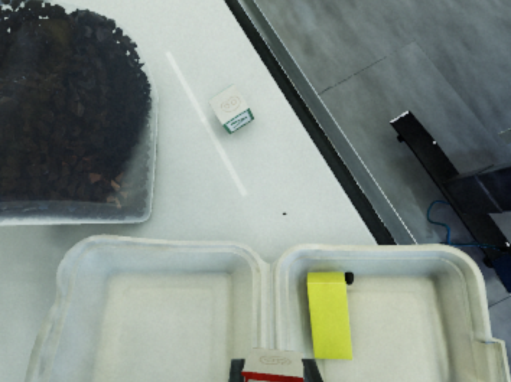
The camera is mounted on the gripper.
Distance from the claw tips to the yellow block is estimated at 9.4 cm.
